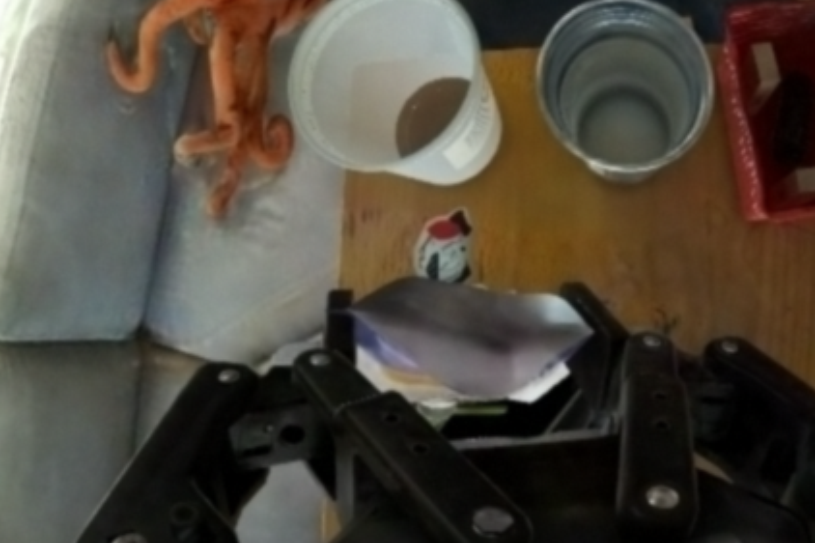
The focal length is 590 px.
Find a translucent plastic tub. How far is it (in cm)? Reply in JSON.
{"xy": [433, 122], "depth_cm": 45.3}
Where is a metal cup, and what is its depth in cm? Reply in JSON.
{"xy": [605, 111], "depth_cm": 39.6}
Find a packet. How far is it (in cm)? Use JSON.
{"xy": [481, 346], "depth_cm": 14.1}
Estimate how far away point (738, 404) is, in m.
0.12
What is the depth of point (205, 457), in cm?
9.2
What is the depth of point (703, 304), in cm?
35.5
